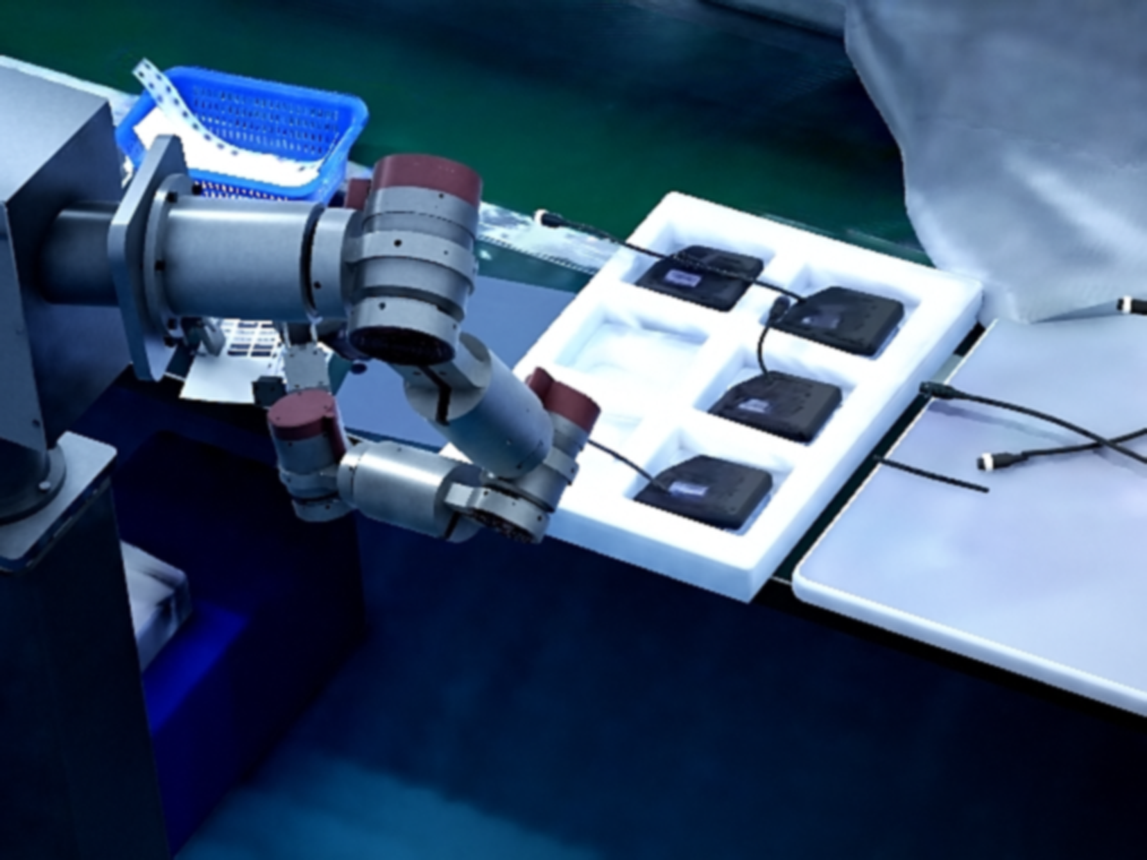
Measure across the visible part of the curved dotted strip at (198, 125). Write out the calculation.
True size ~ 15.0 cm
Endpoints: (132, 71), (238, 157)
Size in pixels = sqrt((238 - 132)**2 + (157 - 71)**2) = 136 px
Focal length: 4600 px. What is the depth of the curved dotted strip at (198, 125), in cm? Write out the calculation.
Depth = focal length * true size / size in pixels = 4600 * 15.0 / 136 = 507.4 cm
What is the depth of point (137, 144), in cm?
491.5
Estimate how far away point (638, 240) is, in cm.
475.0
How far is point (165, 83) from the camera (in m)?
4.962
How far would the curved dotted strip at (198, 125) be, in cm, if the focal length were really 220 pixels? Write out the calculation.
Depth = focal length * true size / size in pixels = 220 * 15.0 / 136 = 24.3 cm
